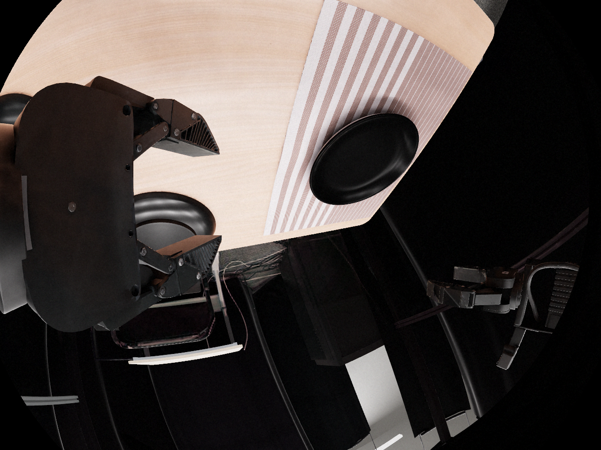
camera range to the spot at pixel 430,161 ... 40.3 in
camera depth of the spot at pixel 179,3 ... 4.2 in
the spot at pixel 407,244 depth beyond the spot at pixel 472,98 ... 24.0 in
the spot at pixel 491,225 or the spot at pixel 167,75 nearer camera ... the spot at pixel 167,75
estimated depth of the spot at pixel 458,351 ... 39.3 in
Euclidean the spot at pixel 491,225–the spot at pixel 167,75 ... 45.5 in
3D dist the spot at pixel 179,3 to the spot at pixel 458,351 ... 66.8 in
